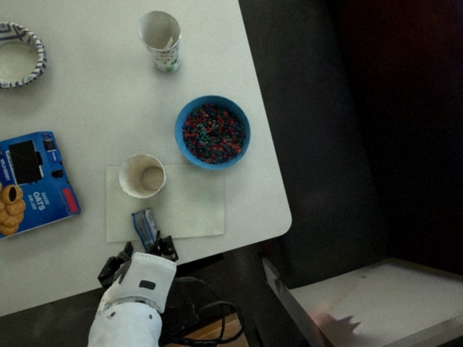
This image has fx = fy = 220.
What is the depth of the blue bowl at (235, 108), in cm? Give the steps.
Actual size ≈ 17.8 cm
Edges: (185, 105), (240, 159)
Size in pixels = sqrt((240 - 185)^2 + (159 - 105)^2) = 77 px
Distance from the camera = focal length * actual size / size in pixels = 220 * 17.8 / 77 = 50.9 cm
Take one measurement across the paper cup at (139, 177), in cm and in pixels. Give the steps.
Actual size ≈ 8.8 cm
Edges: (125, 192), (158, 159)
Size in pixels = sqrt((158 - 125)^2 + (192 - 159)^2) = 47 px
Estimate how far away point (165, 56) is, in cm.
48.3
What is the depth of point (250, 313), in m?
1.291
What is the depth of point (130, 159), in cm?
43.5
